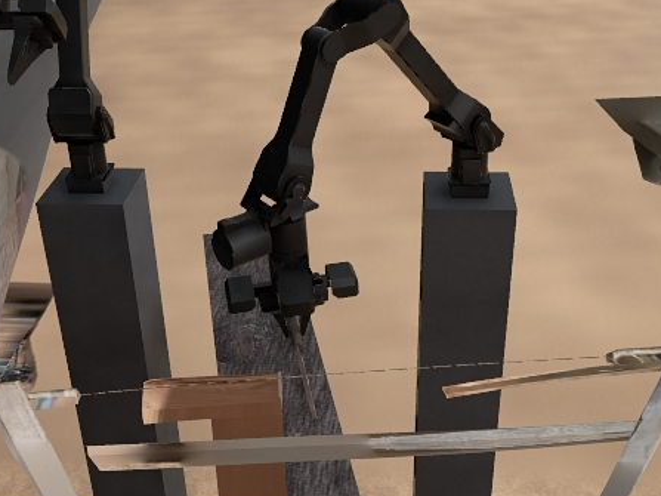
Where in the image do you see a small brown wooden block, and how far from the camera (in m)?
(241, 416), 1.025 m

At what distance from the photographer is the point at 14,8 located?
6.563ft

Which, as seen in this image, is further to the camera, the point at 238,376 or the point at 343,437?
the point at 238,376

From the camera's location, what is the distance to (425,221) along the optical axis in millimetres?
1440

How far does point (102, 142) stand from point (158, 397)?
1.951ft

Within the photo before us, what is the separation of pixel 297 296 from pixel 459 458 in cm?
58.1

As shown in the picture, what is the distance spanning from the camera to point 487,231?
1.44 metres

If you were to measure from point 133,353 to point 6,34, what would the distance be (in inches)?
30.65

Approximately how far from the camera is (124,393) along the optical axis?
5.392ft

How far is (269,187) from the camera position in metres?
1.22

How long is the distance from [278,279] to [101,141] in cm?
40.5

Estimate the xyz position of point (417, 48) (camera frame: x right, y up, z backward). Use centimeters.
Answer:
(11.9, 27.2, -128.0)

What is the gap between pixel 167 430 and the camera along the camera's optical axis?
1.77 metres

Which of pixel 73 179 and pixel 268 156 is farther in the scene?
pixel 73 179

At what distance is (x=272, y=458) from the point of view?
95.0 cm

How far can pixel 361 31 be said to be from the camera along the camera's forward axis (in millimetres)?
1188

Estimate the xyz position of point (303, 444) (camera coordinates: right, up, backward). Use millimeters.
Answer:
(-27, -197, -932)

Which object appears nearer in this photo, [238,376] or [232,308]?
[238,376]
